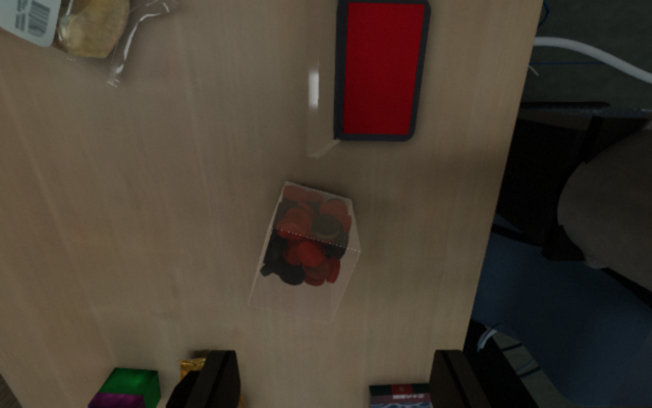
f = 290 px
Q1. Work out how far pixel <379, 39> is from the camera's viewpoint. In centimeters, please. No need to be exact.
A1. 27 centimeters

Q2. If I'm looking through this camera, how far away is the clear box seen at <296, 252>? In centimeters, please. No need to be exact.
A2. 24 centimeters

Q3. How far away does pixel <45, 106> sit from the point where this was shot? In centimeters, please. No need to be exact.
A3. 29 centimeters

